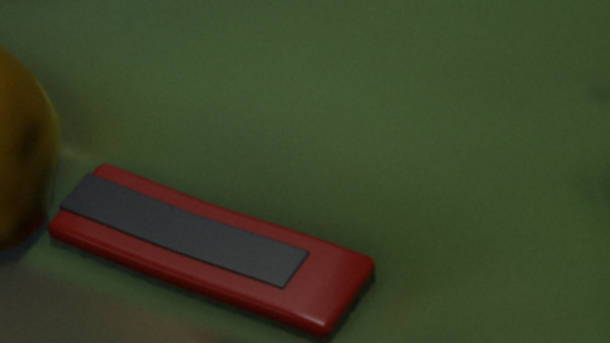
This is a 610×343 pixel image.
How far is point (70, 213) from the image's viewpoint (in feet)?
2.828

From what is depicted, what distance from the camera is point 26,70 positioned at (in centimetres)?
89.7

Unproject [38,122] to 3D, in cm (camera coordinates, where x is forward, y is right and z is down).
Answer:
(88.2, -10.3, -1.9)

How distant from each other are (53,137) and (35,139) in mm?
12

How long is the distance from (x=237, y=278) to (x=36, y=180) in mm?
90

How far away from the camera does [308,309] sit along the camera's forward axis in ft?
2.735

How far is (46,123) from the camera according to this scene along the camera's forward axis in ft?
2.912

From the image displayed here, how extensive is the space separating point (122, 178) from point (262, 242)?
63 mm

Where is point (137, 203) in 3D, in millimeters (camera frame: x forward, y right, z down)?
(864, -63, 12)

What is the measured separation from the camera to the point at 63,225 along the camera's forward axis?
858mm

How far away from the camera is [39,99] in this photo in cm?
88.8

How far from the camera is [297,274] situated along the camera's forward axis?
2.771ft

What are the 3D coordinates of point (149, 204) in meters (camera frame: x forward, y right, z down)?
(0.864, -0.059, 0.013)

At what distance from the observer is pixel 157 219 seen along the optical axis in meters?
0.859

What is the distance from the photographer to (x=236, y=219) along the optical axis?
0.862 meters

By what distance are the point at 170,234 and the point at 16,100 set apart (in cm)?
8.1

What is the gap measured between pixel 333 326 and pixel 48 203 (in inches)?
4.86

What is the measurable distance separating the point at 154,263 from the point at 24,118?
0.080 meters
